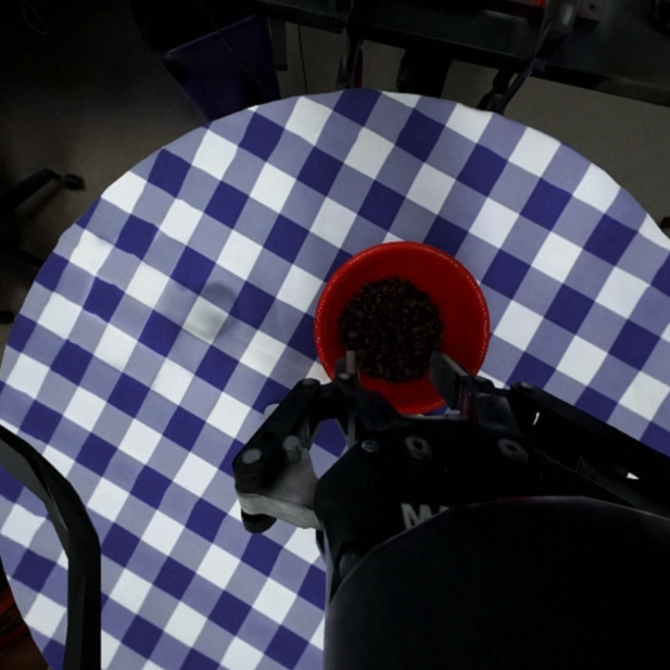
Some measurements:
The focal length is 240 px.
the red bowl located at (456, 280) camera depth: 22.6cm
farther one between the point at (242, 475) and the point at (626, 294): The point at (626, 294)
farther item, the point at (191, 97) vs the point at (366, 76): The point at (366, 76)
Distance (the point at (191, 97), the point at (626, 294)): 112.6cm
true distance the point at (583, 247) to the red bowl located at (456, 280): 17.4cm
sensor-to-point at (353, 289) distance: 25.7cm
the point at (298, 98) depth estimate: 26.9cm
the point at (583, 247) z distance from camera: 26.8cm
